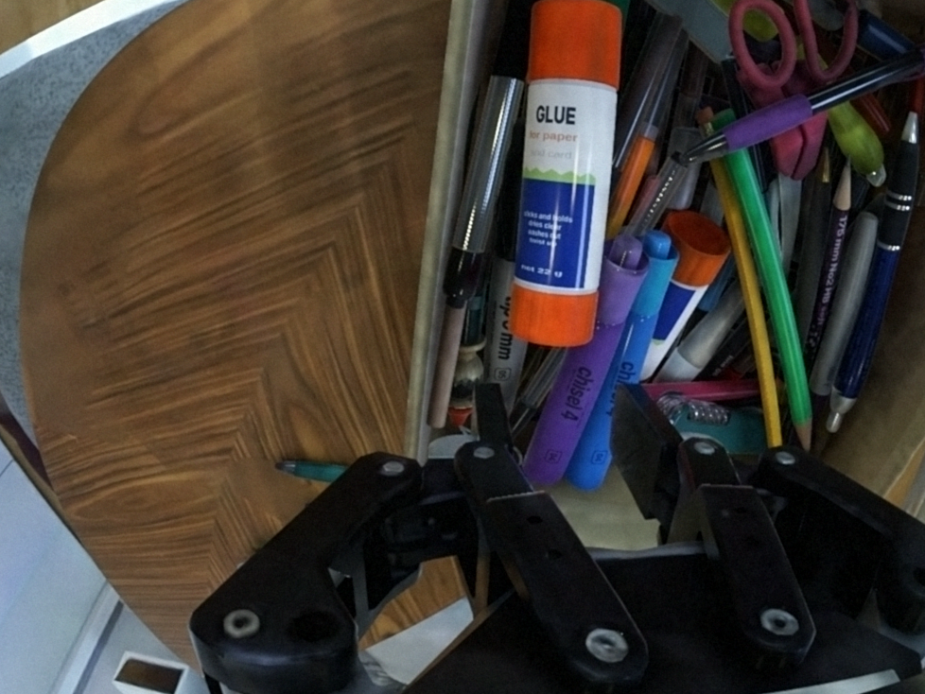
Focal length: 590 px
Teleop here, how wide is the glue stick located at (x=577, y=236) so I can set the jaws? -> 1.0 inches.
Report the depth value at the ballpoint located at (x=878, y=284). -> 7.0 inches.
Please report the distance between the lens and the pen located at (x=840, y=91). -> 5.9 inches.
